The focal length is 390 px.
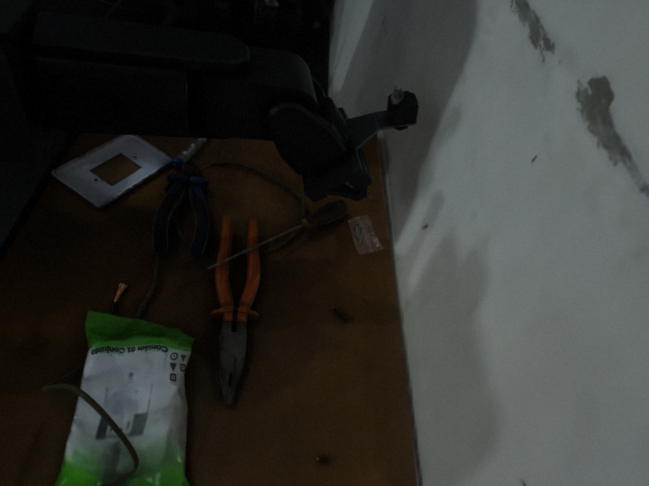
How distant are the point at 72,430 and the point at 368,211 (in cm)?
43.1

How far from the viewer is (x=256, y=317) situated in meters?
0.427

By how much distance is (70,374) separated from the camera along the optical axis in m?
0.338

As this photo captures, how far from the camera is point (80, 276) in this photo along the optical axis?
41.3 centimetres

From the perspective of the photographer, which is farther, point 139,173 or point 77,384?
point 139,173

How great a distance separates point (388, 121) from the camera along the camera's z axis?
1.318 feet

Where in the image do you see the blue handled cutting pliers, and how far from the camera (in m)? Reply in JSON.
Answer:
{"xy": [198, 185], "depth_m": 0.504}

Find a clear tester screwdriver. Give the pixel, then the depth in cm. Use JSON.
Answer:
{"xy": [177, 162], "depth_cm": 52.5}

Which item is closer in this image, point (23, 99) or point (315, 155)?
point (23, 99)

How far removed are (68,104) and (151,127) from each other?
59 millimetres

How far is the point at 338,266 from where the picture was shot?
0.513 meters

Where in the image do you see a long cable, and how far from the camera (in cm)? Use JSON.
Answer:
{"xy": [83, 395], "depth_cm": 26.2}

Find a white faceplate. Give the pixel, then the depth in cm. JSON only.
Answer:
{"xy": [149, 165], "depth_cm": 52.4}

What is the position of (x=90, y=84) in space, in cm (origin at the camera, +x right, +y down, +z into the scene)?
(-17.2, -11.7, 29.0)

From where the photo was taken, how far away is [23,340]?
365 millimetres

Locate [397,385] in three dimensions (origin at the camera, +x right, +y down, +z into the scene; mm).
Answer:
(82, 159, 439)

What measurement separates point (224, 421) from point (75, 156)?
1.249 feet

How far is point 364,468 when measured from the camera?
38.0 centimetres

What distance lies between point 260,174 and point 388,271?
9.10 inches

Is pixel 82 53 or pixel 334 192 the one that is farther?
pixel 334 192

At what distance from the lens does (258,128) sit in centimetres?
35.3

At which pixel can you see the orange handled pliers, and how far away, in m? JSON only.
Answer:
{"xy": [227, 350], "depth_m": 0.396}
